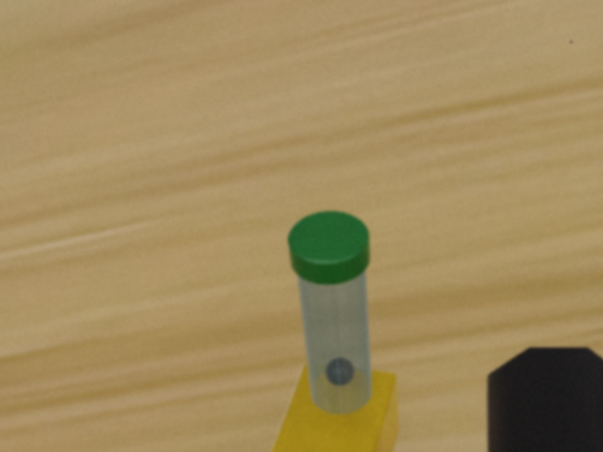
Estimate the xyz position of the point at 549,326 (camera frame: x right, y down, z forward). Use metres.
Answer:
(0.085, 0.034, 0.359)

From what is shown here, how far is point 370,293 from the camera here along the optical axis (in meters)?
0.41

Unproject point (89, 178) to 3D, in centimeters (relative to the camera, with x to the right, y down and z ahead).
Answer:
(-10.3, -2.3, 55.7)

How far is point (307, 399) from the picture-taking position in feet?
0.49

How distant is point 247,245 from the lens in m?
0.46

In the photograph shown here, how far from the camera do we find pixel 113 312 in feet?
1.52

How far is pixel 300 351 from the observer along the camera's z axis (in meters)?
0.40

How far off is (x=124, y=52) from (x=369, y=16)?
159 mm

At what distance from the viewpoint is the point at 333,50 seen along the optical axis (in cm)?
56.6

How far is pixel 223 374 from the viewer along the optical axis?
0.41 meters

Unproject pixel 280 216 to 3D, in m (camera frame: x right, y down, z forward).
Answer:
(-0.008, -0.004, 0.470)

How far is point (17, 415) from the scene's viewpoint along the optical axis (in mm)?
435

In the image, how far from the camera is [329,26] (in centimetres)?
58.8
